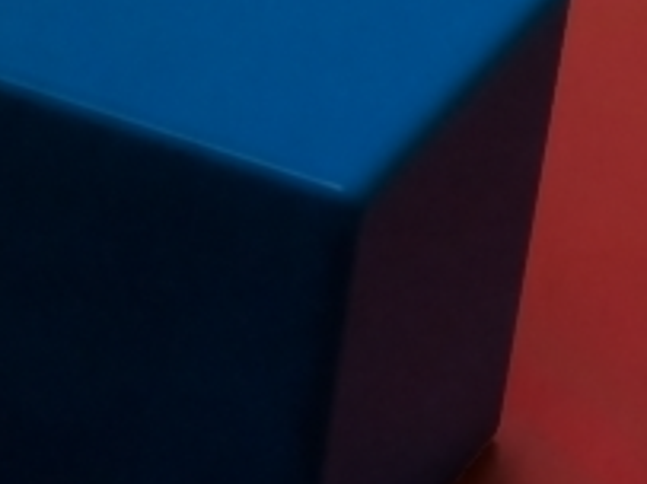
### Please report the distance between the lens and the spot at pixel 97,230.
Somewhere near 42.7 centimetres.

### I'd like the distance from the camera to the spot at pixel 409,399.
I'd estimate 44.9 centimetres.

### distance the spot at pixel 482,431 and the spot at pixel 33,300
I get 5.7 centimetres.

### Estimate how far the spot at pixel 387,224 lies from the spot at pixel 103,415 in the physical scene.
Approximately 2.9 centimetres.

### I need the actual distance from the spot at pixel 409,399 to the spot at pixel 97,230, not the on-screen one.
I'd say 3.6 centimetres.

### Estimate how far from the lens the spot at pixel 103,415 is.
I'd say 43.5 centimetres.

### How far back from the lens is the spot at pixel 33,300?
That's 43.3 centimetres.

